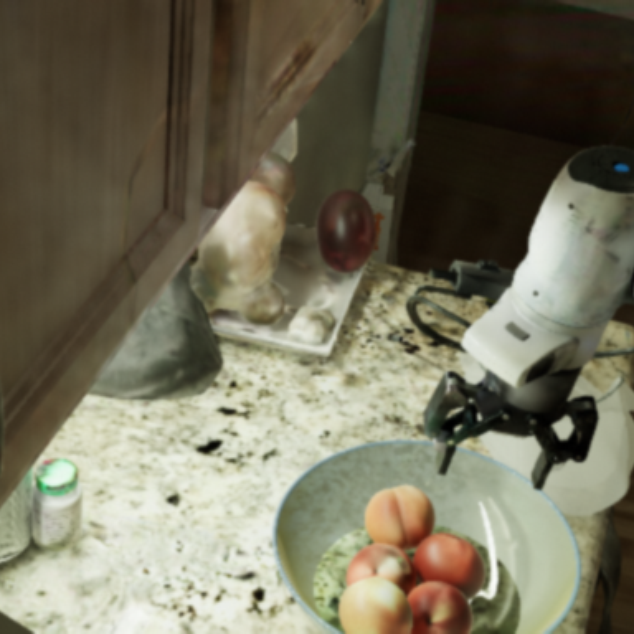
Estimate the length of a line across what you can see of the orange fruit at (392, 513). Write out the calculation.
Actual size ≈ 6.7 cm
Endpoints: (368, 506), (434, 526)
Size in the image = √((434 - 368)² + (526 - 506)²) = 69 px
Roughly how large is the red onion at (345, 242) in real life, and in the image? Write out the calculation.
Actual size ≈ 11.0 cm
Endpoints: (345, 188), (345, 273)
Size in the image = 273 - 188 = 85 px
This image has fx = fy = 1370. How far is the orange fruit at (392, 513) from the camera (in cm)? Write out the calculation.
Distance = focal length · actual size / size in the image = 1370 · 6.7 / 69 = 133.0 cm
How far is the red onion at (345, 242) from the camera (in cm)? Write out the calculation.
Distance = focal length · actual size / size in the image = 1370 · 11.0 / 85 = 177.3 cm
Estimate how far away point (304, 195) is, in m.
2.666
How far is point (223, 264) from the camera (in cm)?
160.0
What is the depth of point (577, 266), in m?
1.071
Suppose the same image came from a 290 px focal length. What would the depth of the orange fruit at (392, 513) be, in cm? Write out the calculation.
Distance = focal length · actual size / size in the image = 290 · 6.7 / 69 = 28.2 cm
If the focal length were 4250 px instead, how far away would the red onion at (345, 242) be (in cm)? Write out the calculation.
Distance = focal length · actual size / size in the image = 4250 · 11.0 / 85 = 550.0 cm
